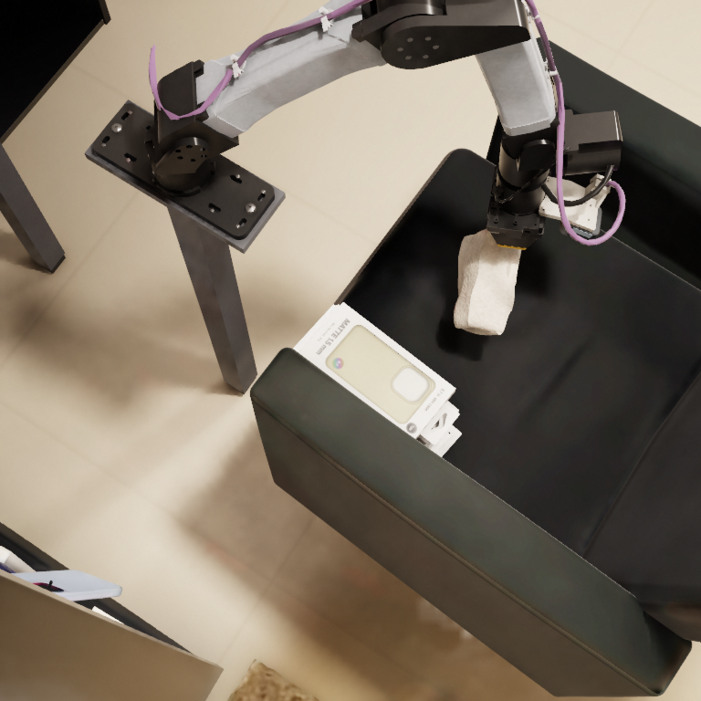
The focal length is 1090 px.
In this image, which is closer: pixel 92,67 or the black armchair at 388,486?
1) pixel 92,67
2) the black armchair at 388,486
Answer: 2) the black armchair at 388,486
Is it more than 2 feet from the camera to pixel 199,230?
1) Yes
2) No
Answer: 1) Yes
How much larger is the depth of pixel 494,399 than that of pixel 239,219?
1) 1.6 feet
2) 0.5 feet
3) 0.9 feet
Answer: 3) 0.9 feet
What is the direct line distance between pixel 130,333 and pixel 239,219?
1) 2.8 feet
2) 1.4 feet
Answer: 1) 2.8 feet
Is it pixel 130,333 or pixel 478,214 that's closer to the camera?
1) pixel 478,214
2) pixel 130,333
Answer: 1) pixel 478,214
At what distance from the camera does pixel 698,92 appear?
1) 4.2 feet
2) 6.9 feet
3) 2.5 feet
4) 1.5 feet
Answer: 2) 6.9 feet
